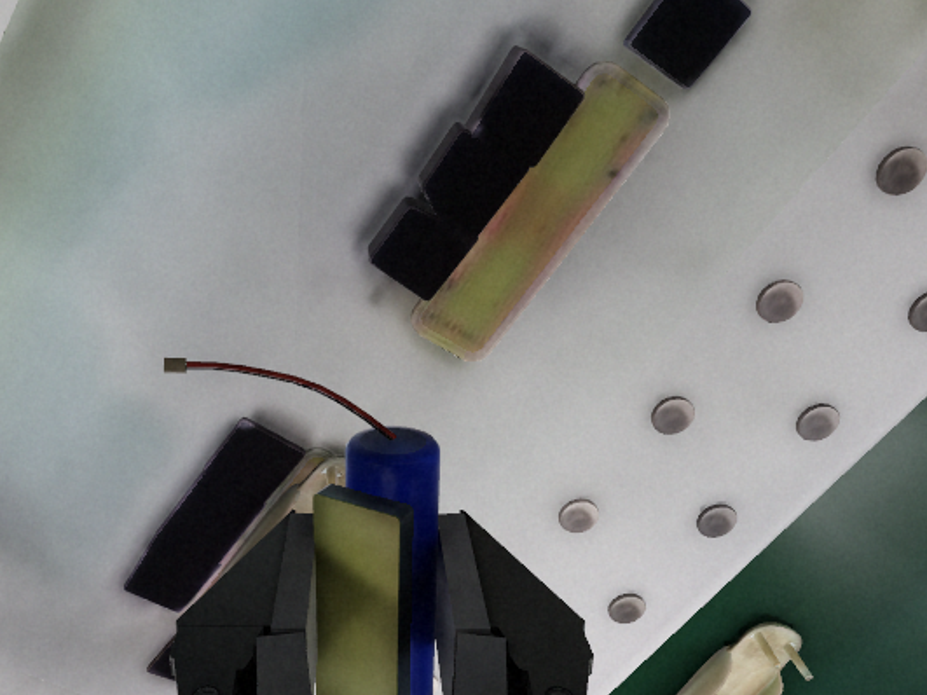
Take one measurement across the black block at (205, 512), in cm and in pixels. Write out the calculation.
True size ≈ 2.7 cm
Edges: (183, 495), (239, 538)
Apparent size = √((239 - 183)² + (538 - 495)²) = 71 px
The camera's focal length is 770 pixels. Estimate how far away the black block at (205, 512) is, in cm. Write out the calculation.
Depth = focal length × true size / apparent size = 770 × 2.7 / 71 = 29.3 cm
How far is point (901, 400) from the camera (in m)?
0.278
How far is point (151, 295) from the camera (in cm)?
24.4
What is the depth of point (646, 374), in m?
0.267
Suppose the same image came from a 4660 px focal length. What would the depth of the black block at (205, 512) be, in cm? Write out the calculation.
Depth = focal length × true size / apparent size = 4660 × 2.7 / 71 = 177.2 cm
